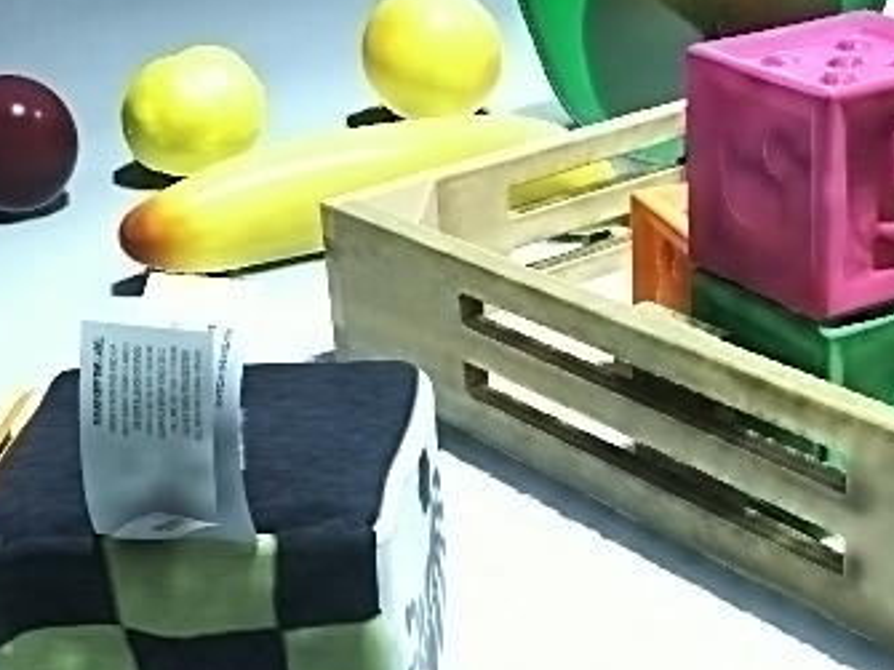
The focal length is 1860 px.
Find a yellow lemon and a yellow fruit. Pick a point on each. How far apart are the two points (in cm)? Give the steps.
Yellow lemon: pixel (180, 92), depth ≈ 72.1 cm
Yellow fruit: pixel (455, 38), depth ≈ 75.8 cm
Difference in the image plane ≈ 11.0 cm
Depth difference = 75.8 − 72.1 = 3.7 cm
Straight-line distance = √(difference in the image plane² + depth difference²) = √(11.0² + 3.7²) = 11.6 cm
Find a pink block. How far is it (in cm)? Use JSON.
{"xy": [820, 193], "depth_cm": 40.1}
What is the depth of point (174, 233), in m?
0.62
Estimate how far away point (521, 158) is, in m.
0.57
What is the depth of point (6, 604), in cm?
31.1
